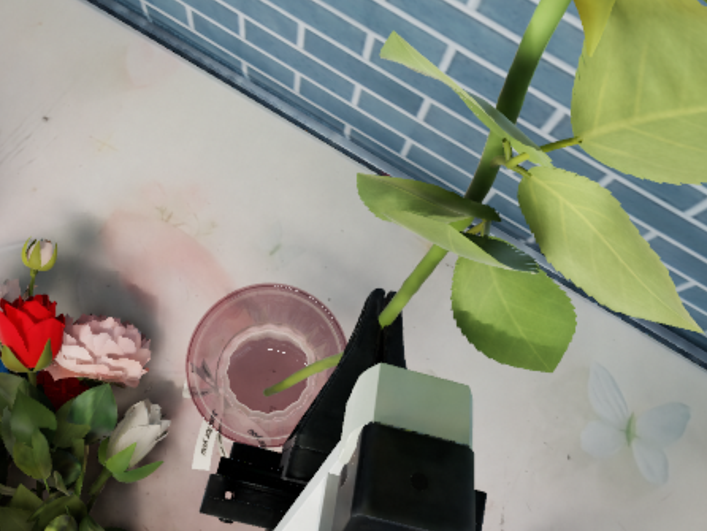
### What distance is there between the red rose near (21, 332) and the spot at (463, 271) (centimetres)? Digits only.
41.9

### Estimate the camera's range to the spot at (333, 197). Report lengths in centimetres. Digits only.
68.7

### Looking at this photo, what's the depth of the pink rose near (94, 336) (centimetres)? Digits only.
56.7

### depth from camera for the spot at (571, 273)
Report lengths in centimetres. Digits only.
18.0

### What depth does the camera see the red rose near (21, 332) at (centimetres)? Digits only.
52.8

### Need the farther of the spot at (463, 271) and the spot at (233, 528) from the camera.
spot at (233, 528)

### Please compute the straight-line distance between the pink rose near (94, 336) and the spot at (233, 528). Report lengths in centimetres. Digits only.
19.7

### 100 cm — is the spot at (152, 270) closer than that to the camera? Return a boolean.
true

